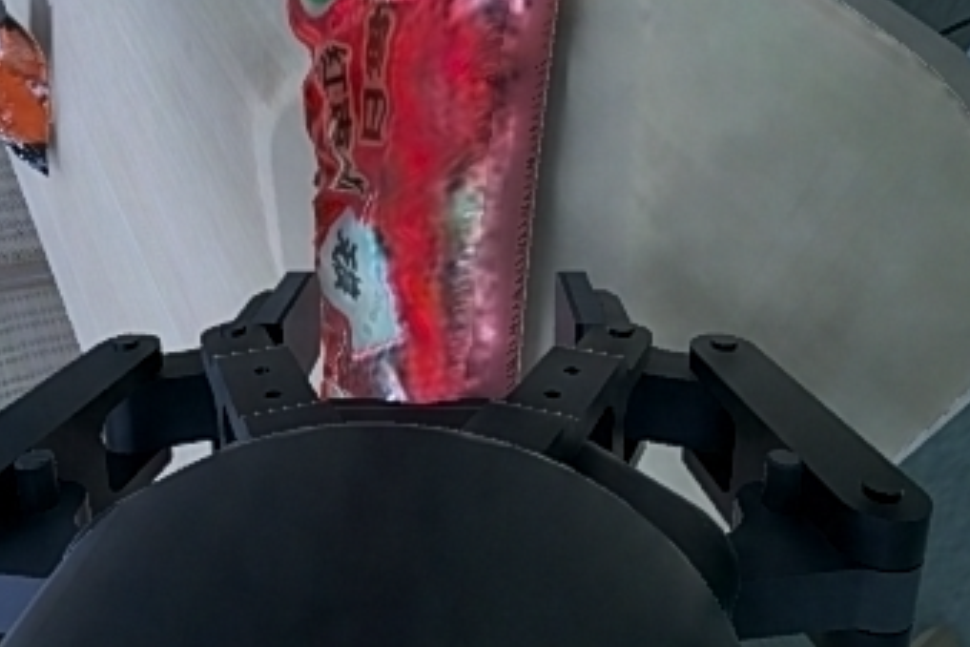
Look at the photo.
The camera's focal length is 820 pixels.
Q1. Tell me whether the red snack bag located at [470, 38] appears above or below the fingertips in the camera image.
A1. above

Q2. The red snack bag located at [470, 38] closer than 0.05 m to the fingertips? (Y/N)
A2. N

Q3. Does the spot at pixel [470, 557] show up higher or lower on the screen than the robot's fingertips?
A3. lower

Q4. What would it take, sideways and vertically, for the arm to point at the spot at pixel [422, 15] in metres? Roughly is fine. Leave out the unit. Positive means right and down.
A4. (-0.01, -0.07)

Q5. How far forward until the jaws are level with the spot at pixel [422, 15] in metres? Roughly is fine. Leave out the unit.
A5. 0.05

